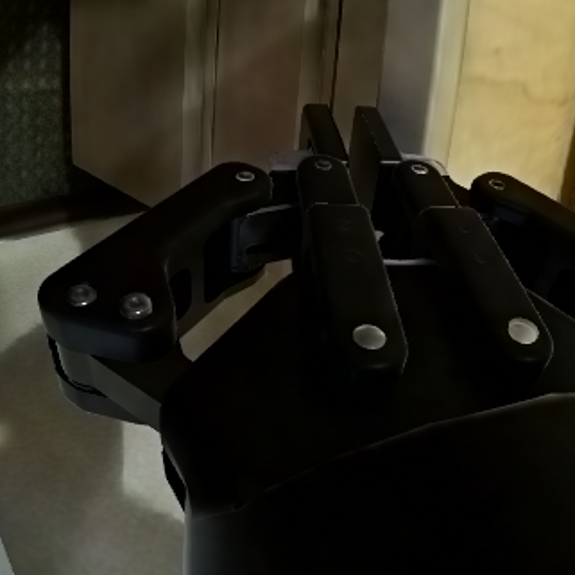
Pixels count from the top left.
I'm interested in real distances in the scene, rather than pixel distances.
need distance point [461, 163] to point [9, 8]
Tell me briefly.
Going straight from point [461, 163] to point [9, 8] covers 27.7 in.
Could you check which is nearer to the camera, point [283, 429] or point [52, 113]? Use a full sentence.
Comparing point [283, 429] and point [52, 113], the smaller distance from the camera belongs to point [283, 429].
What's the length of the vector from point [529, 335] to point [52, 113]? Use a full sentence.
Taking depth into account, point [529, 335] and point [52, 113] are 32.4 in apart.
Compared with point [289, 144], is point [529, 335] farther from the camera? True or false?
False
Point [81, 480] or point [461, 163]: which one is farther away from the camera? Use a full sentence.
Between point [81, 480] and point [461, 163], the greater distance from the camera belongs to point [81, 480].
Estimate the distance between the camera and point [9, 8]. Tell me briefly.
The camera sees point [9, 8] at a depth of 25.1 in.
